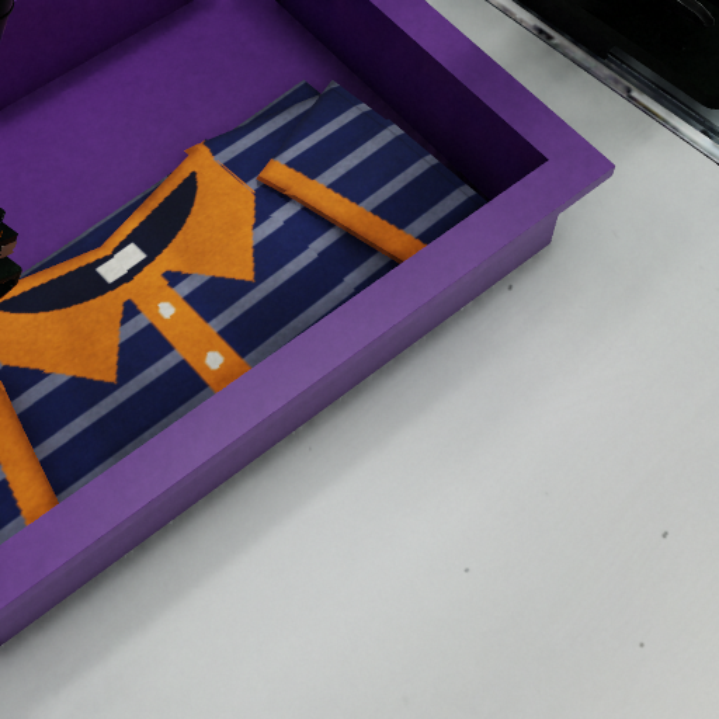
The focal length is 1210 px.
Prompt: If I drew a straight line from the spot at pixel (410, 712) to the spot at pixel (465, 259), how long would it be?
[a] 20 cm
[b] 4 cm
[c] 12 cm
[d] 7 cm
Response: a

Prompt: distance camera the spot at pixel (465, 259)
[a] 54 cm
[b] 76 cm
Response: a

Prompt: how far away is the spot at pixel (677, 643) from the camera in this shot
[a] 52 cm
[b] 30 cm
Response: a

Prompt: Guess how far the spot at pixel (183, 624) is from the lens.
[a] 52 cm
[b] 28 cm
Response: a

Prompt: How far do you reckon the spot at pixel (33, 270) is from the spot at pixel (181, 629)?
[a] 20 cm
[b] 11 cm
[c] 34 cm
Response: a

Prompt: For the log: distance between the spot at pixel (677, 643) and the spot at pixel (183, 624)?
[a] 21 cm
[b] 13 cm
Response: a

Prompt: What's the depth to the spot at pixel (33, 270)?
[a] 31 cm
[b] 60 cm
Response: b

